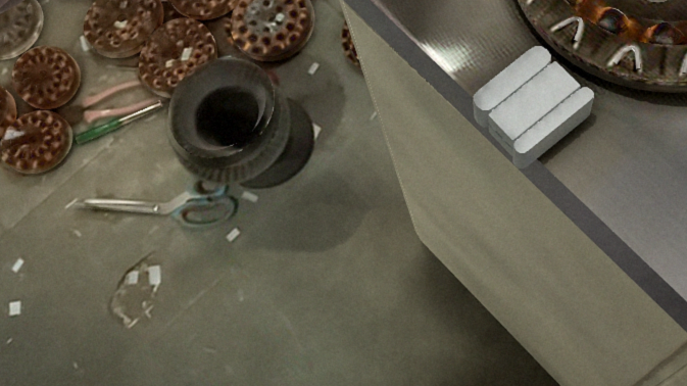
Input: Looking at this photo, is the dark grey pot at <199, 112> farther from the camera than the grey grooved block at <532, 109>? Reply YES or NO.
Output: YES
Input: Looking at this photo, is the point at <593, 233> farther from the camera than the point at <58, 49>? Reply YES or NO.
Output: NO
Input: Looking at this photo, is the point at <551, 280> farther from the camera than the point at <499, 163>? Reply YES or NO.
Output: YES
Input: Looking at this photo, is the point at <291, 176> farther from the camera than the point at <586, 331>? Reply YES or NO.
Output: YES
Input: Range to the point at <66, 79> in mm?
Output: Approximately 1393 mm
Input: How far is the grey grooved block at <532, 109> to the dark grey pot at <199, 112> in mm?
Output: Approximately 1010 mm
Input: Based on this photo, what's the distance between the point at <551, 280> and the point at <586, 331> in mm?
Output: Approximately 65 mm
